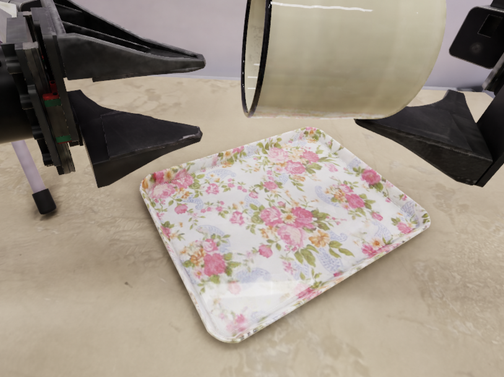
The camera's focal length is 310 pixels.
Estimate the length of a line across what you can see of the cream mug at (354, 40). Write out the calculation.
Physical span ≈ 11.7 cm
Endpoints: (243, 30), (440, 49)
Apparent span = √((440 − 243)² + (49 − 30)²) = 198 px
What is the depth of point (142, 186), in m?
0.37
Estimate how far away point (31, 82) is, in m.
0.15
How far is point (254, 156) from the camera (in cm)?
44.4
